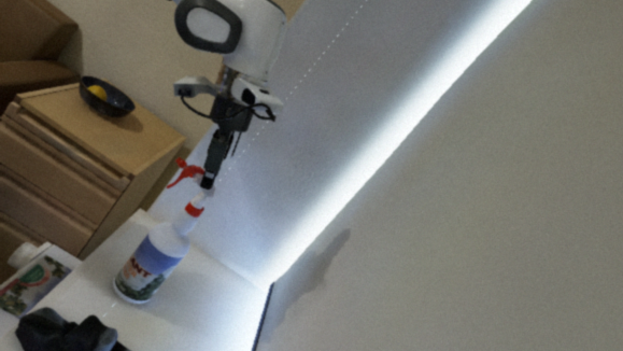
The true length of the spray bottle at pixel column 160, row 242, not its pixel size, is 22.7 centimeters.
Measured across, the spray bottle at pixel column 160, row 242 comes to 8.2 centimeters.
